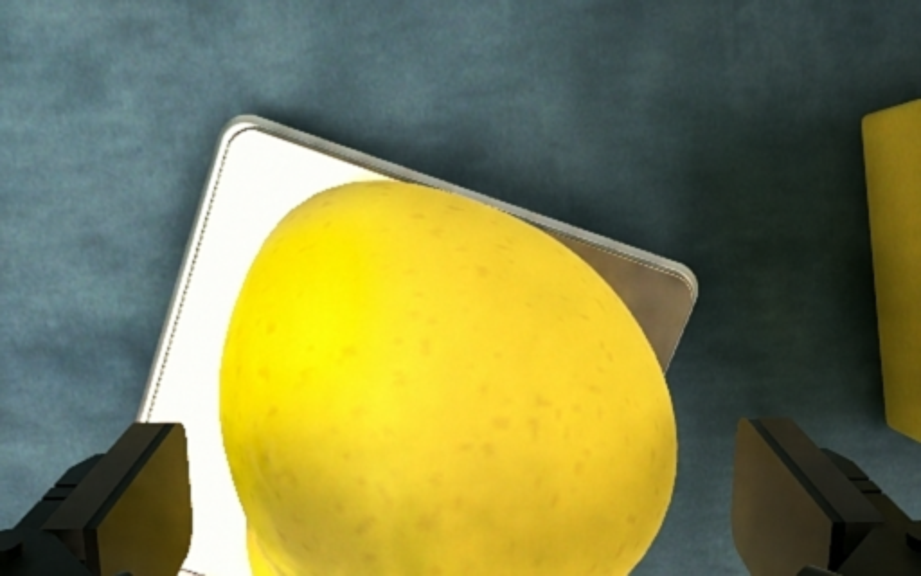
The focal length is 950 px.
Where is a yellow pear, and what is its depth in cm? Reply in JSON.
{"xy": [529, 384], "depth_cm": 13.1}
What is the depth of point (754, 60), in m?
0.203
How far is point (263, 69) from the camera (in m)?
0.201
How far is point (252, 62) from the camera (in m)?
0.201
